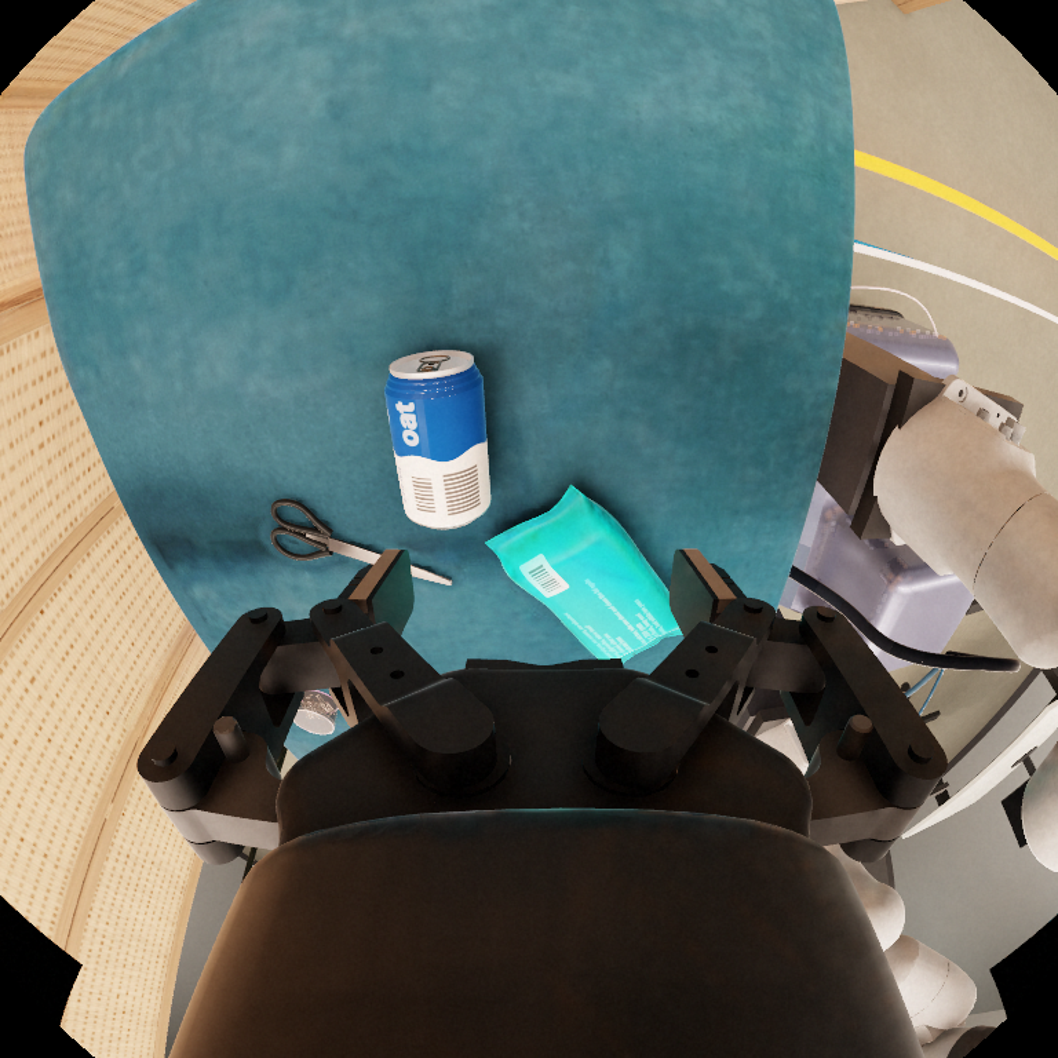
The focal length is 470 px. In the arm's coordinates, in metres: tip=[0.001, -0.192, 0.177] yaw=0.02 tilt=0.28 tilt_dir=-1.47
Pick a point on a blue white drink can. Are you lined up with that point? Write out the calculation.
Blue white drink can: pixel (451, 491)
Spot straight below the gripper: (532, 377)
Gap right in the picture ≈ -0.055 m
Gap up in the picture ≈ -0.055 m
Picture right, in the arm's axes = (cos(yaw), sin(yaw)) = (cos(0.02), sin(0.02)) = (1.000, 0.020)
Picture up, in the arm's axes = (-sin(yaw), cos(yaw)) = (-0.020, 1.000)
Move = gap right * picture right + gap up * picture up = -0.055 * (1.000, 0.020) + (-0.055) * (-0.020, 1.000) = (-0.054, -0.056) m
New position = tip + move = (0.001, -0.192) + (-0.054, -0.056) = (-0.053, -0.248) m
Distance to move = sqrt((-0.054)^2 + (-0.056)^2) = 0.078 m
Lined up (within 0.02 m)? 0.078 >= 0.02, so no
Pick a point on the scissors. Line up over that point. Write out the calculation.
Scissors: pixel (338, 546)
Spot straight below the gripper: (532, 377)
Gap right in the picture ≈ -0.178 m
Gap up in the picture ≈ -0.142 m
Picture right, in the arm's axes = (cos(yaw), sin(yaw)) = (cos(0.02), sin(0.02)) = (1.000, 0.020)
Picture up, in the arm's axes = (-sin(yaw), cos(yaw)) = (-0.020, 1.000)
Move = gap right * picture right + gap up * picture up = -0.178 * (1.000, 0.020) + (-0.142) * (-0.020, 1.000) = (-0.175, -0.146) m
New position = tip + move = (0.001, -0.192) + (-0.175, -0.146) = (-0.174, -0.338) m
Distance to move = sqrt((-0.175)^2 + (-0.146)^2) = 0.228 m
Lined up already (within 0.02 m)? 0.228 >= 0.02, so no
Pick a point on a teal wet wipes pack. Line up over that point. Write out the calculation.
Teal wet wipes pack: pixel (577, 583)
Spot straight below the gripper: (532, 377)
Gap right in the picture ≈ 0.035 m
Gap up in the picture ≈ -0.159 m
Picture right, in the arm's axes = (cos(yaw), sin(yaw)) = (cos(0.02), sin(0.02)) = (1.000, 0.020)
Picture up, in the arm's axes = (-sin(yaw), cos(yaw)) = (-0.020, 1.000)
Move = gap right * picture right + gap up * picture up = 0.035 * (1.000, 0.020) + (-0.159) * (-0.020, 1.000) = (0.038, -0.158) m
New position = tip + move = (0.001, -0.192) + (0.038, -0.158) = (0.039, -0.350) m
Distance to move = sqrt(0.038^2 + (-0.158)^2) = 0.163 m
Lined up already (within 0.02 m)? 0.163 >= 0.02, so no
